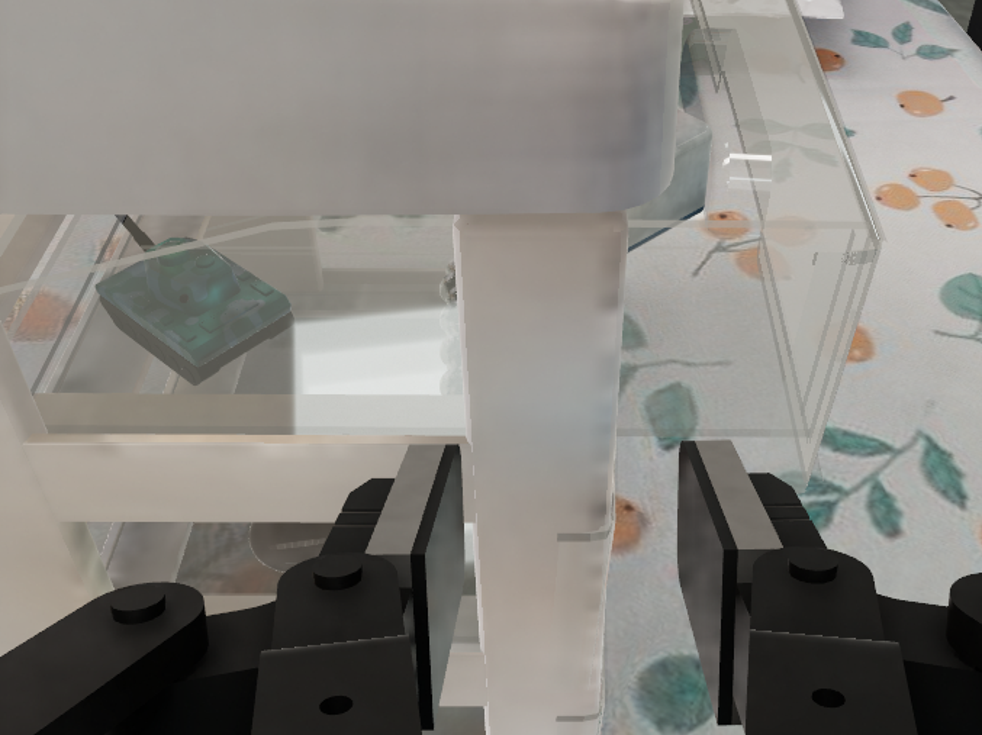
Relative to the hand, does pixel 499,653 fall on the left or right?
Left
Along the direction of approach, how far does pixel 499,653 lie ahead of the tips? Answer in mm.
~61 mm
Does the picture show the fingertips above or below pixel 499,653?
Above
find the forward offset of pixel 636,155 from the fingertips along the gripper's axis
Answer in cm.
~0.9 cm
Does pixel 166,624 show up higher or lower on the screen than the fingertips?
Lower
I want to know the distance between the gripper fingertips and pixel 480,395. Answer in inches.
~1.3 in
